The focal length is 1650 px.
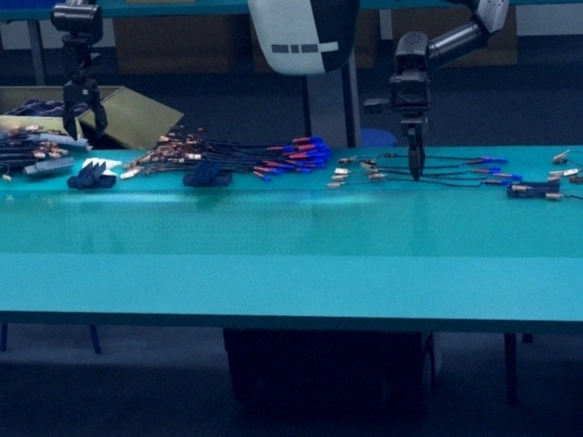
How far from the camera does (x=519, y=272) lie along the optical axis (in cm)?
375.4

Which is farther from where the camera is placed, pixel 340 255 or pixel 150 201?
pixel 150 201

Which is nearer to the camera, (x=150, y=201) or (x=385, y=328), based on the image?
(x=385, y=328)

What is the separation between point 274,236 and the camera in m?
4.101

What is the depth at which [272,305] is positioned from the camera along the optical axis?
370.1 cm

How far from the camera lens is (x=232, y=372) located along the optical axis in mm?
4810

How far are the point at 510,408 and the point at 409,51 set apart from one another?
3.794 feet

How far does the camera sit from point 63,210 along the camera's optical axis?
14.496 feet

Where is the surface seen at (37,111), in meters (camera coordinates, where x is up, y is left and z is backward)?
(0.339, 0.803, -5.216)

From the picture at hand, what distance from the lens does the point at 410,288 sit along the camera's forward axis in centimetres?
372.2

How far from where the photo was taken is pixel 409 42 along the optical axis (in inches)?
167.70

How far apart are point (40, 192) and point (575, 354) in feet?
5.596

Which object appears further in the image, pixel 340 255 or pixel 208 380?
pixel 208 380

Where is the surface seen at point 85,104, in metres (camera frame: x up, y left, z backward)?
(0.366, 0.660, -5.272)

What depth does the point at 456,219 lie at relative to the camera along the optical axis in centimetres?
410.0

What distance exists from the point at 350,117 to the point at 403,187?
46.6 cm

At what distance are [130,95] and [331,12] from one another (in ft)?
3.645

